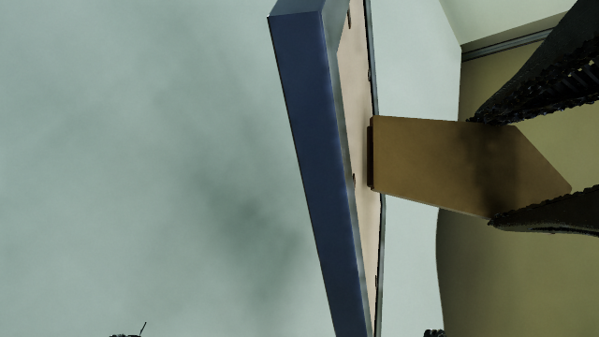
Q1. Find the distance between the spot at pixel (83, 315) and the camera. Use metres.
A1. 0.184

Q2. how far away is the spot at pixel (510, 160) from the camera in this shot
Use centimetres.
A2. 23.8

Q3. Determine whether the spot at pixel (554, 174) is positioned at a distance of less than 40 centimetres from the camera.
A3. yes

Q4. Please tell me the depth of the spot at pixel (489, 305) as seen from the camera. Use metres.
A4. 0.513

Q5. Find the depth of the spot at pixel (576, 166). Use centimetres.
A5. 54.4

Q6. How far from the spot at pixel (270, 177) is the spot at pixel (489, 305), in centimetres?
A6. 35.0

